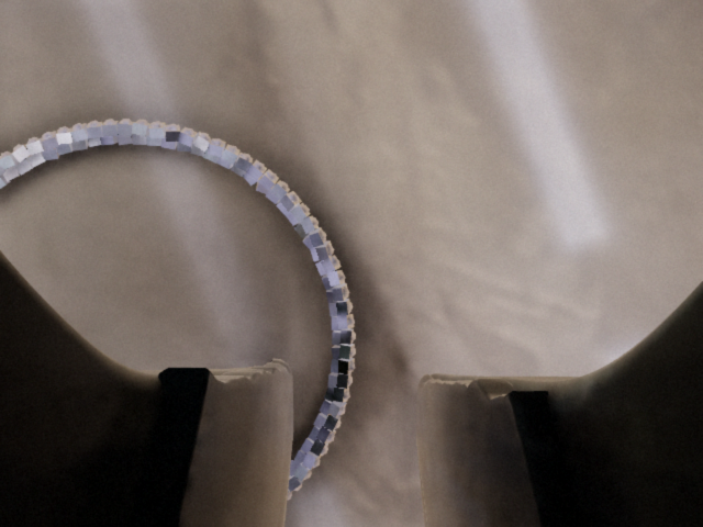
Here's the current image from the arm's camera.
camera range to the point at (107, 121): 4.8 inches
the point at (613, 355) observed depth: 5.2 inches
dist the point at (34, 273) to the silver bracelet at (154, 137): 1.1 inches
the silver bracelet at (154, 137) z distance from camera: 4.8 inches
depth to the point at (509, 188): 5.1 inches
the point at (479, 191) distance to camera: 5.1 inches
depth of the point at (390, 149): 5.1 inches
